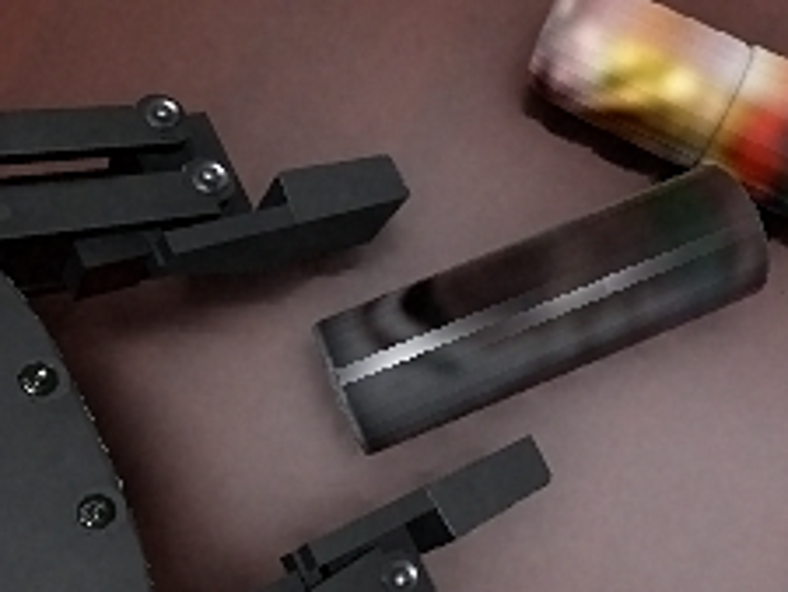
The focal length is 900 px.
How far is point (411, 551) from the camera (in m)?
0.116
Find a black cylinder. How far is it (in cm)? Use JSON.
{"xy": [653, 267], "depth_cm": 13.4}
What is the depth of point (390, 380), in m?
0.131
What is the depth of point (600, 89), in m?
0.143
